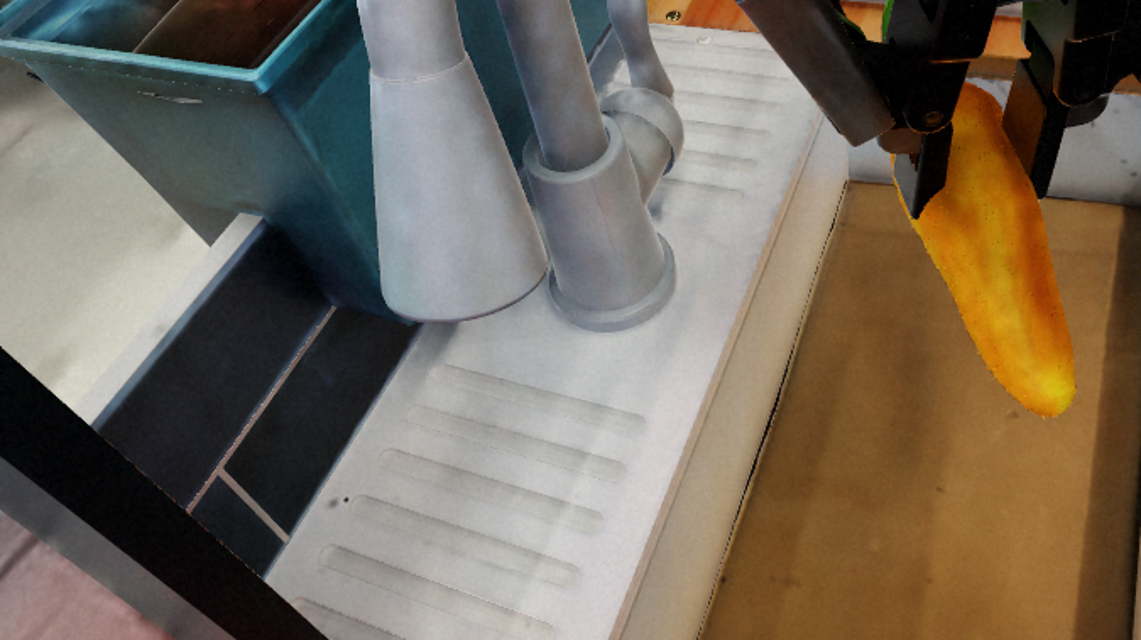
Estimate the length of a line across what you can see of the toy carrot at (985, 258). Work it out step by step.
Real size ≈ 2.9 cm
Edges: (943, 275), (1046, 235)
Size in pixels = √((1046 - 943)² + (275 - 235)²) = 110 px
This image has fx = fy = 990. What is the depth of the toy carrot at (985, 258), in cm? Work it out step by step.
Distance = focal length × real size / size in pixels = 990 × 2.9 / 110 = 26.1 cm
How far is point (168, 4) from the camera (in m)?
0.308
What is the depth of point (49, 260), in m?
1.322
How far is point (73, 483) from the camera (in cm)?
16.9
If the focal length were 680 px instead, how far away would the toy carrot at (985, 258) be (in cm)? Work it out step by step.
Distance = focal length × real size / size in pixels = 680 × 2.9 / 110 = 17.9 cm
